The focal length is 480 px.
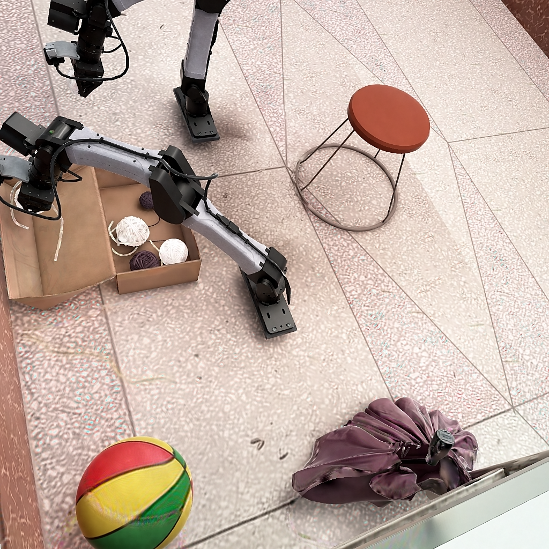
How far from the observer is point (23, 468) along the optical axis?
86.3 centimetres

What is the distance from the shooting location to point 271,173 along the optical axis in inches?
56.52

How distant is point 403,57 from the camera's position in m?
1.86

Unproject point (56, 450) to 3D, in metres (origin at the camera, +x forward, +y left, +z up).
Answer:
(0.966, 0.442, -0.356)

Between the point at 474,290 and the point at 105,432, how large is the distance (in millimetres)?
1060

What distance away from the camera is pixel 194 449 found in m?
1.02

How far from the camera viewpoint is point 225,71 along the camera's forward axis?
160.2 cm

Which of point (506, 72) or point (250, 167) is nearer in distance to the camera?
point (250, 167)

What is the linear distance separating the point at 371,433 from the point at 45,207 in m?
0.86

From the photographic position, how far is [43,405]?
999 mm

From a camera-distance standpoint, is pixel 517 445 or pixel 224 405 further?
pixel 517 445

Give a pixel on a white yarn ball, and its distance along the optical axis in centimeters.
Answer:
(136, 227), 116.4 centimeters

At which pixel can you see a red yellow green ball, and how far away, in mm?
[157, 495], 794 mm

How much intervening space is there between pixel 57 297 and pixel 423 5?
195.3 cm

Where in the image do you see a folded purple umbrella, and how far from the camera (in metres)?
[367,468], 0.925 metres

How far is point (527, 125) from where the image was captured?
1836 mm

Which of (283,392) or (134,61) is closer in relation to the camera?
(283,392)

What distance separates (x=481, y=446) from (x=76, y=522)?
36.55 inches

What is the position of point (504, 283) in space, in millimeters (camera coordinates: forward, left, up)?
(1437, -694, -28)

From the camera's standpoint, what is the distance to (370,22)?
1.93 metres
